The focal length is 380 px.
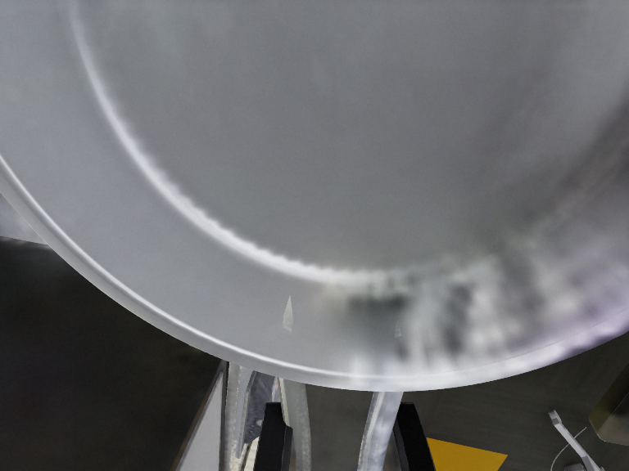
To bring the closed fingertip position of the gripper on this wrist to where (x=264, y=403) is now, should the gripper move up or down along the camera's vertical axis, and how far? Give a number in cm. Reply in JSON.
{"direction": "down", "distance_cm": 12.0}

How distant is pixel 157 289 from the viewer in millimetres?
73

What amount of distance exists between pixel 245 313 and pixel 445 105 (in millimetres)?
57

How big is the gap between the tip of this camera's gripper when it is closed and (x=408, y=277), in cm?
4.4

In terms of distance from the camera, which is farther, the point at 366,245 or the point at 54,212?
the point at 366,245

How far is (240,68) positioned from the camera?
7.2cm

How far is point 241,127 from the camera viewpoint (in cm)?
7.7

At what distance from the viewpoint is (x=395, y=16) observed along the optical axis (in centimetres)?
6.5

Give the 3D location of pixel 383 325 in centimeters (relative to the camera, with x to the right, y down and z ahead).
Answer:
(1.5, 1.9, 8.1)

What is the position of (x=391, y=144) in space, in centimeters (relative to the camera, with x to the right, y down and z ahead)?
(1.5, -1.8, 7.5)

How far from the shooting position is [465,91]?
69 mm

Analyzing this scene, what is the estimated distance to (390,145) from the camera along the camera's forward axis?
2.98 inches

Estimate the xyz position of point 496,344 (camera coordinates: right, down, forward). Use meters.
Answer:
(0.033, 0.020, 0.069)

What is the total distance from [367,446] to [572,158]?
0.243 feet

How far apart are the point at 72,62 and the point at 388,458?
0.107m

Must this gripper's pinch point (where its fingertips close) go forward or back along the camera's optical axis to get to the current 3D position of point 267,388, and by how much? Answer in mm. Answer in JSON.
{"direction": "forward", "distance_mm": 299}

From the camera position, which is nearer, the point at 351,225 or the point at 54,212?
the point at 54,212

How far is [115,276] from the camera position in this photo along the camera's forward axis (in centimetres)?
6.9

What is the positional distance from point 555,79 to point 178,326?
0.268ft

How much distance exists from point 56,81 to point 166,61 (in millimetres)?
19

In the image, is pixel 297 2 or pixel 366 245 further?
pixel 366 245

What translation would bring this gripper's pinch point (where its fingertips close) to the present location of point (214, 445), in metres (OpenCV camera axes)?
(-0.084, 0.116, 0.203)

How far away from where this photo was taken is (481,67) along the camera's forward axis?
67 mm

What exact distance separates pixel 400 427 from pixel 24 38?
0.102m

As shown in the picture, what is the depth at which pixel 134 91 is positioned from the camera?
7.6cm
